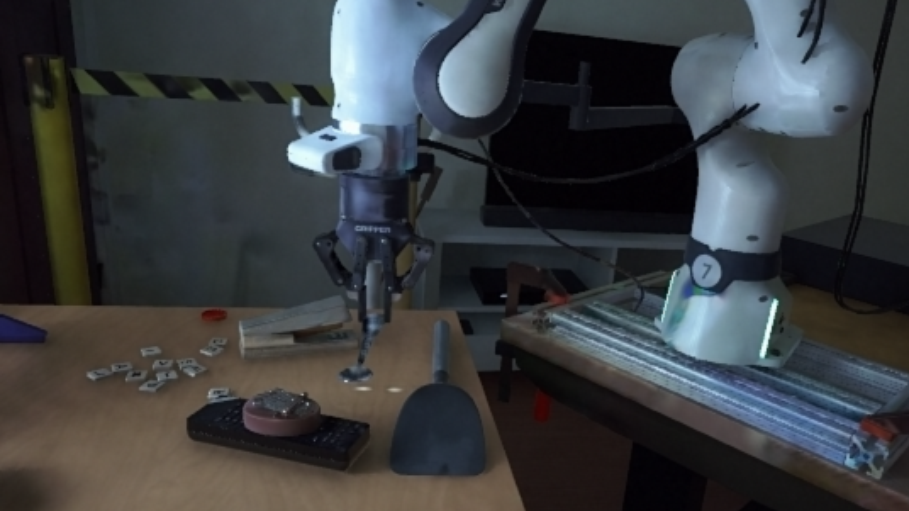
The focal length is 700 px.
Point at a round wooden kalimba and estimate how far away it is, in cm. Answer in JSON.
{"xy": [258, 413], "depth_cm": 63.2}
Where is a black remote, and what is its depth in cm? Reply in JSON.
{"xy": [224, 421], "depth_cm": 64.4}
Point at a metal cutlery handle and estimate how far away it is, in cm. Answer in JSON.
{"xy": [370, 320], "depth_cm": 81.2}
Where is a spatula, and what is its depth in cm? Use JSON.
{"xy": [431, 438], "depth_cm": 67.7}
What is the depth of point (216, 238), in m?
2.443
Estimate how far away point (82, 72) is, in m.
1.386
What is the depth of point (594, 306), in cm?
106.7
